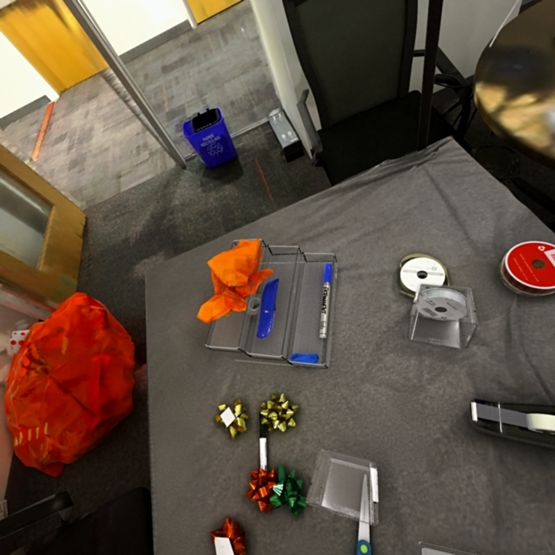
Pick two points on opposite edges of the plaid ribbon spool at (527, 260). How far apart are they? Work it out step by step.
Actual span ≈ 9.9 cm
Opposite edges: (527, 241), (527, 294)
Span in the image = 294 − 241 = 53 px
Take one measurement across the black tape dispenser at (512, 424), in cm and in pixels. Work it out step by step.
Actual span ≈ 5.6 cm
Opposite edges: (511, 439), (514, 402)
Span in the image = √((514 − 511)² + (439 − 402)²) = 37 px
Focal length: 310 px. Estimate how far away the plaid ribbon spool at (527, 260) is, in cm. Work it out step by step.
Distance = focal length × actual span ÷ span in the image = 310 × 9.9 ÷ 53 = 57.9 cm
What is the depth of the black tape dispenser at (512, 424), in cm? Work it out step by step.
Distance = focal length × actual span ÷ span in the image = 310 × 5.6 ÷ 37 = 46.9 cm
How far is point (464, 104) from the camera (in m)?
1.111
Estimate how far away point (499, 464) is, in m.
0.470
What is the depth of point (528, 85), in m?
0.847
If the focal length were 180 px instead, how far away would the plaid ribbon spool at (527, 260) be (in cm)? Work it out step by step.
Distance = focal length × actual span ÷ span in the image = 180 × 9.9 ÷ 53 = 33.6 cm
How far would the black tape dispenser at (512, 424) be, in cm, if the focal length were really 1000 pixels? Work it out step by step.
Distance = focal length × actual span ÷ span in the image = 1000 × 5.6 ÷ 37 = 151.4 cm
